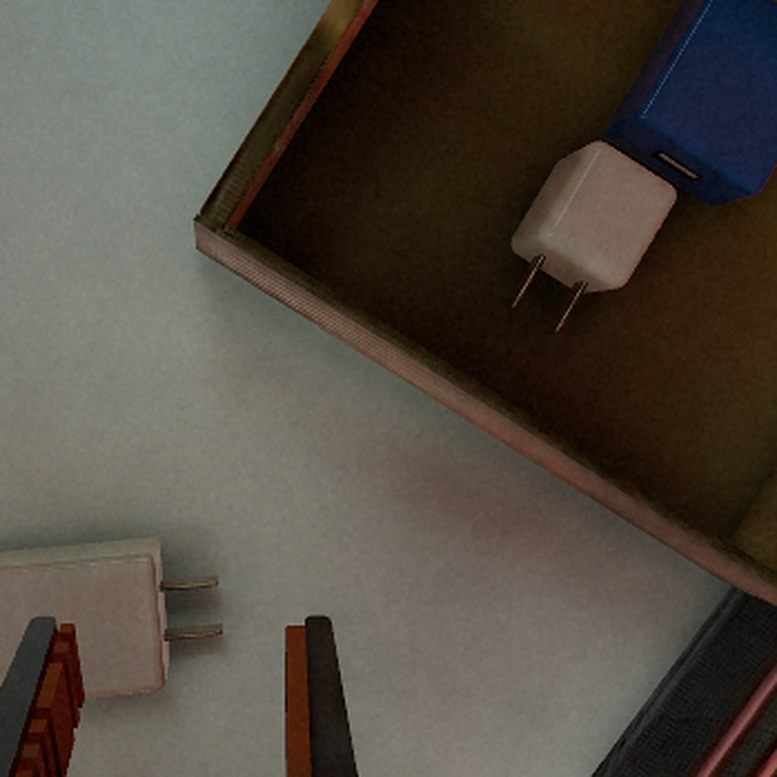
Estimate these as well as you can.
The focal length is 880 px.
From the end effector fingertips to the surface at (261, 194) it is 13 centimeters.
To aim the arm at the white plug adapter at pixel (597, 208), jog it 9 centimeters right and 4 centimeters up.
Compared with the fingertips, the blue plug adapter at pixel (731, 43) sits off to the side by 13 centimeters right.
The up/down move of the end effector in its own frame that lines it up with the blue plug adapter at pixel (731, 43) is 7 centimeters up.
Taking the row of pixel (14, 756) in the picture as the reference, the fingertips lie above it.
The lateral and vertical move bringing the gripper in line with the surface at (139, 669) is 2 centimeters left and 6 centimeters down.
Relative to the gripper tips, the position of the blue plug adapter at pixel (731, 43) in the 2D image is higher.
